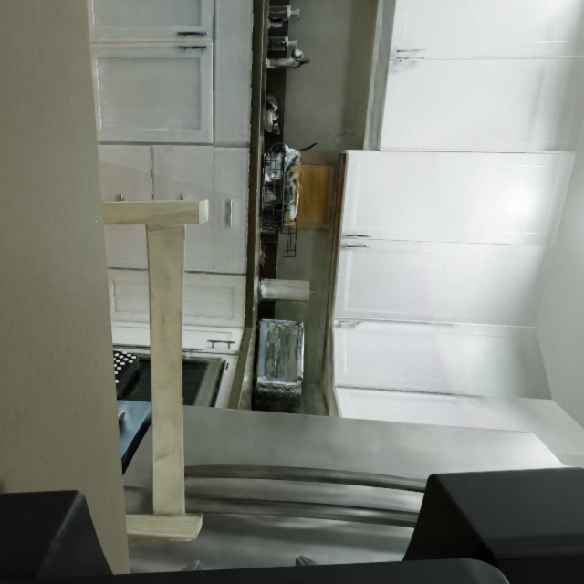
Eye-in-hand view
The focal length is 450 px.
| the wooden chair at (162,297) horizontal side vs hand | left |
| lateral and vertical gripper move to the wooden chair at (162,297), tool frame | left 8.4 cm and down 5.4 cm |
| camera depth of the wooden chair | 56.7 cm |
